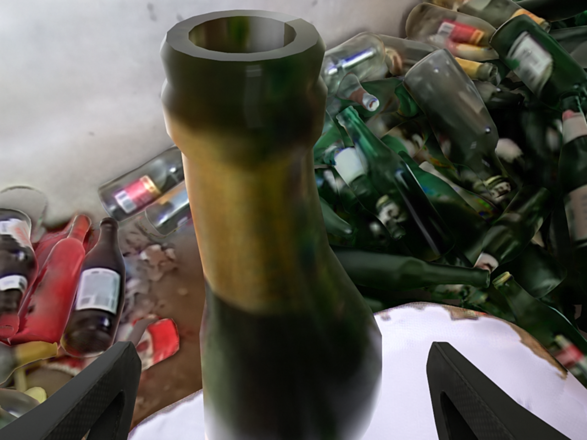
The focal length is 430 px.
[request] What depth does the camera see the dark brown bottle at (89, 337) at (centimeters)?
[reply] 57.1cm.
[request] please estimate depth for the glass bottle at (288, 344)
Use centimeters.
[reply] 10.7cm.
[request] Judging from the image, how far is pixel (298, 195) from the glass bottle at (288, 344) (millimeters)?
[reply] 42mm.
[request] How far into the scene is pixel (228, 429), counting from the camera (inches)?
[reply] 5.3in.
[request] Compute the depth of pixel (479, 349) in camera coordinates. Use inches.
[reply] 12.6in.
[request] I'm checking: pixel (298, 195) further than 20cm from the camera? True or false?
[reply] False.
